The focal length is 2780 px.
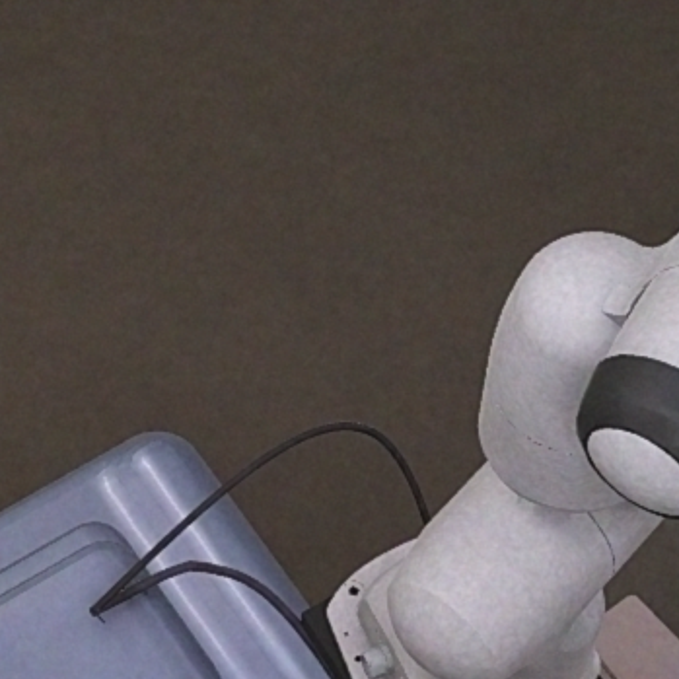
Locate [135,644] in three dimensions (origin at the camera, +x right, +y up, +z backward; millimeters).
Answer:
(-154, -230, -2098)

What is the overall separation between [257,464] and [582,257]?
0.634 m

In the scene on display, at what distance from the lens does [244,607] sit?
2517 mm

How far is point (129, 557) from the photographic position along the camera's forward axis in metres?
2.143

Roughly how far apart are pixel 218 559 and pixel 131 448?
146 millimetres

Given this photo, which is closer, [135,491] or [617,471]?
[617,471]

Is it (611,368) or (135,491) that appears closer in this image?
(611,368)

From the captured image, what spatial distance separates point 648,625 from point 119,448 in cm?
57.7

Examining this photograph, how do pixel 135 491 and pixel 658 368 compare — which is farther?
pixel 135 491

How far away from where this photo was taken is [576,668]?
192.0 cm

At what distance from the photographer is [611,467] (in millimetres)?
1476

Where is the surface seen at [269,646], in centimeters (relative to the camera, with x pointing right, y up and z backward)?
(-6.3, -27.6, -250.1)

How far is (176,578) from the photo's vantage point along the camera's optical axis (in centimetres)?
254.6

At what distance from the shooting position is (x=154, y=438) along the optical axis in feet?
8.556

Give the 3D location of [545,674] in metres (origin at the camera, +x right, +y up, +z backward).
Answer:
(0.140, -0.227, -1.894)

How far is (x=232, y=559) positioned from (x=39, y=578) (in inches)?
17.02

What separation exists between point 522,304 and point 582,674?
466 millimetres

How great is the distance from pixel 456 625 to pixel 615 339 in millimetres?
296

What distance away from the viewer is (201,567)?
2158 millimetres

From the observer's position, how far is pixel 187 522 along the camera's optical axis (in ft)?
6.940

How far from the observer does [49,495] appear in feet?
8.496
